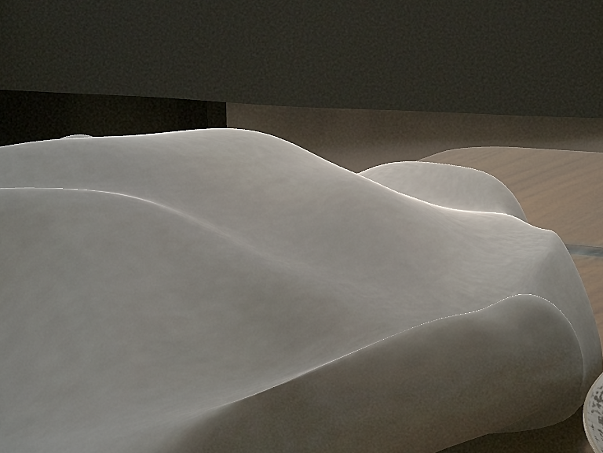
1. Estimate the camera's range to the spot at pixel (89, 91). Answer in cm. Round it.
227 cm
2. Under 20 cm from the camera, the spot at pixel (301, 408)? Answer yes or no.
no
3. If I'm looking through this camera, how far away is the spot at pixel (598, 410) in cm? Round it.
39 cm
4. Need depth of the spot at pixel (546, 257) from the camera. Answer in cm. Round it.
45 cm
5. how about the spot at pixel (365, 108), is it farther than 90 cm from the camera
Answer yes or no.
yes
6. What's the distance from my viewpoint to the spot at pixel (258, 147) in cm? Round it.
46 cm
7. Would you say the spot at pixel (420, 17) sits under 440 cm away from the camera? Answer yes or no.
yes
